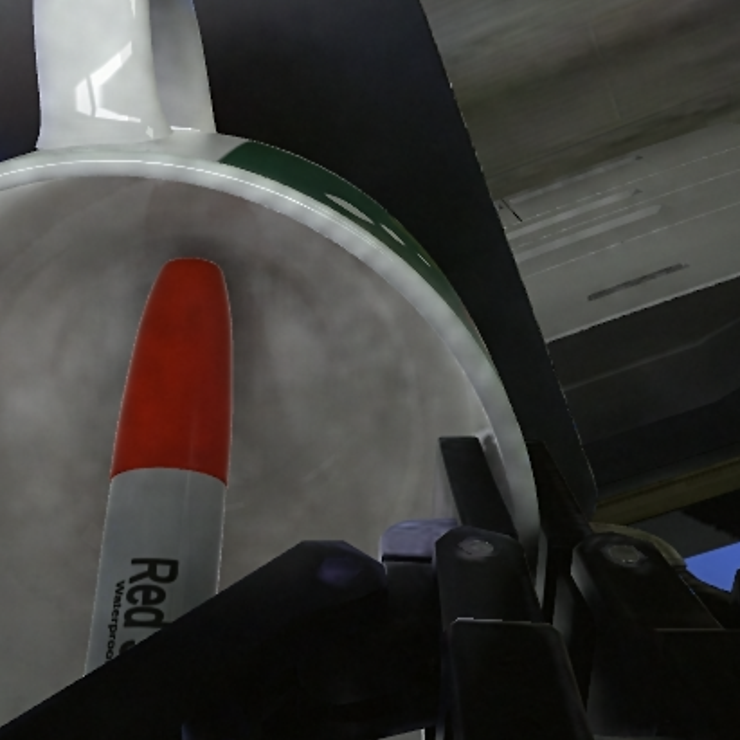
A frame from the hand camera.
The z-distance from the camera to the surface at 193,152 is 12.9 cm.
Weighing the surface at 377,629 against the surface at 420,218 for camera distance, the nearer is the surface at 377,629.
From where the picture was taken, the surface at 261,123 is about 24.6 cm away.
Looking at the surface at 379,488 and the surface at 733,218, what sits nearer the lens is the surface at 379,488.
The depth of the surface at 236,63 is 24.1 cm.
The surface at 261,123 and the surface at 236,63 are 1.6 cm apart.
